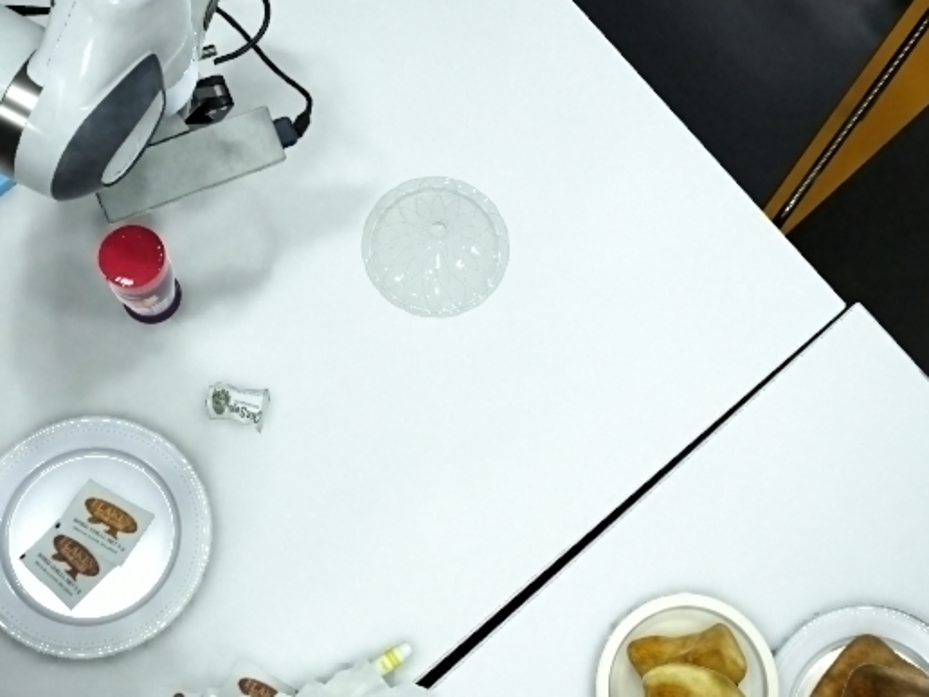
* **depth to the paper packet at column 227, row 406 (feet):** 4
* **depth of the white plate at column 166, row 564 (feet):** 4
